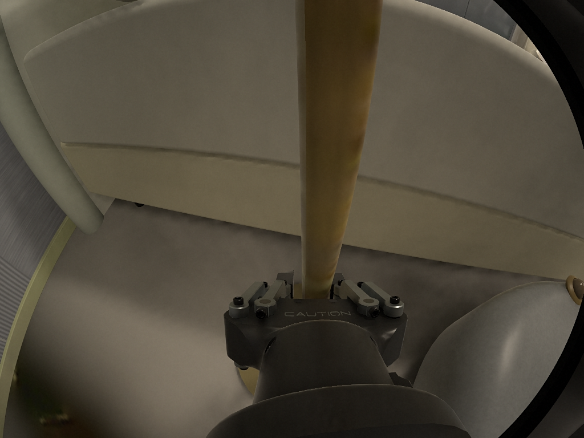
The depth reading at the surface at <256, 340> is 0.100 m.
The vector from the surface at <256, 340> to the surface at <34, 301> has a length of 0.805 m.
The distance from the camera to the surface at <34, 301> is 0.422 m.
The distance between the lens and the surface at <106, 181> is 0.481 m.
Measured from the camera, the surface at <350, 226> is 0.434 m away.
